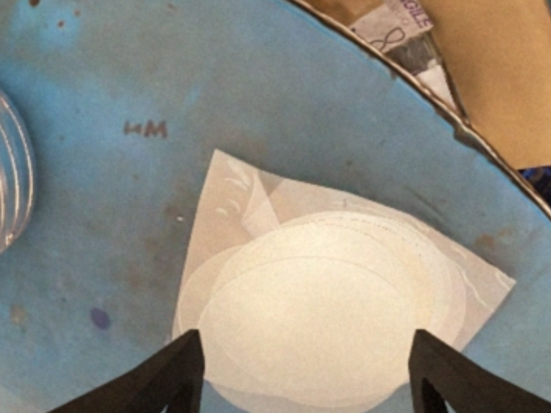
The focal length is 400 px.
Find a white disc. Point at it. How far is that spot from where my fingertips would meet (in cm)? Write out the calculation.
Where the fingertips would meet: pixel (307, 347), depth ≈ 11.5 cm
White disc: pixel (322, 362), depth ≈ 11.7 cm
Forward = object depth − fingertip depth = 11.7 − 11.5 = 0.2 cm
Right of the fingertips ≈ 0.5 cm
Down from the fingertips ≈ 0.5 cm
Distance = √(forward² + right² + down²) = √(0.2² + 0.5² + 0.5²) = 0.7 cm
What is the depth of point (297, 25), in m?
0.094
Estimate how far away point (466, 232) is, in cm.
12.2
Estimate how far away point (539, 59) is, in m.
0.164
